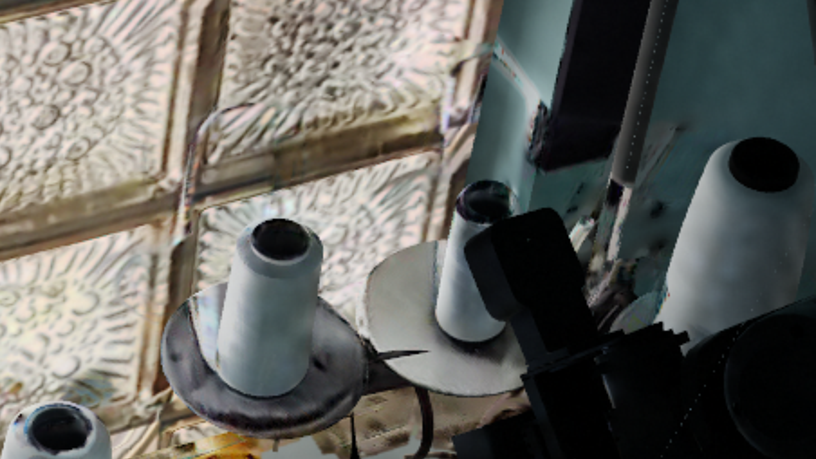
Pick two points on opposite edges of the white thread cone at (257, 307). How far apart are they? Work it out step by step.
Physical size ≈ 5.2 cm
Edge pixels: (224, 303), (315, 315)
Size in pixels = √((315 - 224)² + (315 - 303)²) = 92 px
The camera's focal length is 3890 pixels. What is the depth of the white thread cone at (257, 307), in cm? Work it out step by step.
Distance = focal length × physical size / size in pixels = 3890 × 5.2 / 92 = 219.9 cm
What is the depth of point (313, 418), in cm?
224.3
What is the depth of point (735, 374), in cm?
189.8
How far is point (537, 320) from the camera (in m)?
2.004
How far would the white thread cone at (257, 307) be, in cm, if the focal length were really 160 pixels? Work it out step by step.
Distance = focal length × physical size / size in pixels = 160 × 5.2 / 92 = 9.0 cm
